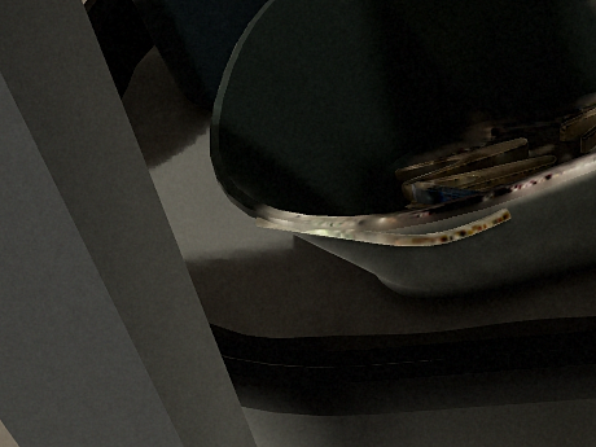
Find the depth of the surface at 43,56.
It's 6 inches away.
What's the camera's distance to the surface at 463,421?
Depth: 15 inches.
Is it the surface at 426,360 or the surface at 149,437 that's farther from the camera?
The farther one is the surface at 426,360.
